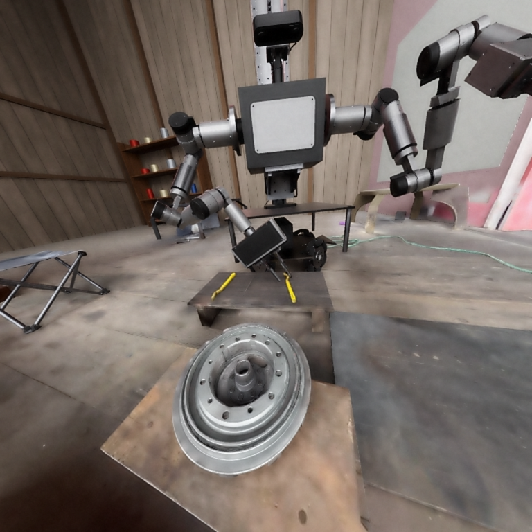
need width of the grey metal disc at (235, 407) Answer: That'd be about 192 millimetres.
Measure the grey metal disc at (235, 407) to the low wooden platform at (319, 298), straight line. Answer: Around 350 millimetres, point to point.
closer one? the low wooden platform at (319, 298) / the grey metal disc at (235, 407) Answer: The grey metal disc, by the look of it.
